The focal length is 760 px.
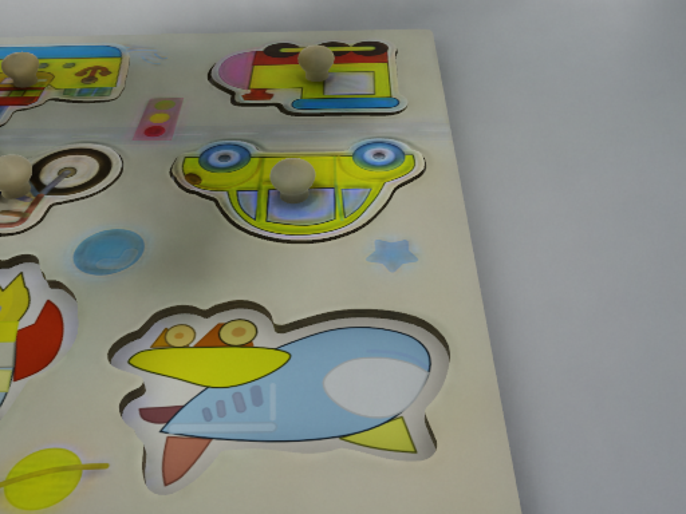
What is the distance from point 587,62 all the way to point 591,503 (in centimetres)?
19.4

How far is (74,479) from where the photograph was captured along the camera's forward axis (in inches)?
6.04

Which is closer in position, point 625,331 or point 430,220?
point 625,331

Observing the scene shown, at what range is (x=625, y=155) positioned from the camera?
9.61 inches

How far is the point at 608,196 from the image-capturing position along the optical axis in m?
0.228

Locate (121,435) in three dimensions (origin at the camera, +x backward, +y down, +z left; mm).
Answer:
(-161, 38, 47)

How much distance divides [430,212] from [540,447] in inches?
3.06

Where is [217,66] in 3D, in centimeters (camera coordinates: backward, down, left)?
(-28.6, -7.2, 4.7)

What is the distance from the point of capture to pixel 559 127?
0.847 feet

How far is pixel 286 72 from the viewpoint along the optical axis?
0.280 metres

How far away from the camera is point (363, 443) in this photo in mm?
161

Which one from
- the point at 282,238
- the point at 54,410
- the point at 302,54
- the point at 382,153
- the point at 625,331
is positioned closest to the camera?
the point at 54,410

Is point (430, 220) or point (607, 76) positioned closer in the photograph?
point (430, 220)

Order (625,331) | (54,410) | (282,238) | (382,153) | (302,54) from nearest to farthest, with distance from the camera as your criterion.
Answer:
(54,410)
(625,331)
(282,238)
(382,153)
(302,54)

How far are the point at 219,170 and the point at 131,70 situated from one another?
0.081m

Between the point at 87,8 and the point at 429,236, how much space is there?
22.6 cm

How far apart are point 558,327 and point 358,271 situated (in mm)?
52

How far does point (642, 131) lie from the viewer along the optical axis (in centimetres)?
25.5

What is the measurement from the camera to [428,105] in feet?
0.855

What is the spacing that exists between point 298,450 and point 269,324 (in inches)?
1.50

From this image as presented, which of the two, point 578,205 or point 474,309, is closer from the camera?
point 474,309

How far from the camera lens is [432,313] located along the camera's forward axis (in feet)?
0.608

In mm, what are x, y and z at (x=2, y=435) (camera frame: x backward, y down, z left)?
(-162, 38, 73)
